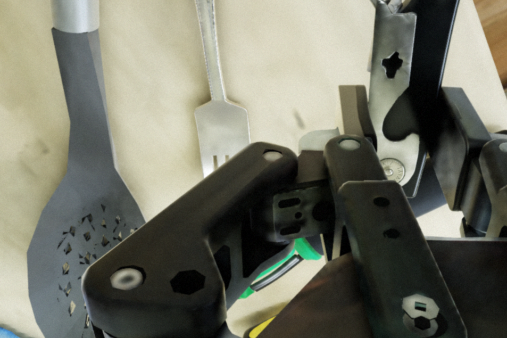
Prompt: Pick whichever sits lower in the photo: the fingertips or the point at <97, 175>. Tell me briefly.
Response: In the photo, the point at <97, 175> appears lower than the fingertips.

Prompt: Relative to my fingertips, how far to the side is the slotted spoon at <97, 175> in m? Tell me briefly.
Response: Roughly 0.127 m left for the slotted spoon at <97, 175>.

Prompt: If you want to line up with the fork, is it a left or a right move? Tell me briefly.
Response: Left!

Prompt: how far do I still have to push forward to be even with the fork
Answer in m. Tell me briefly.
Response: Looks like 0.070 m.

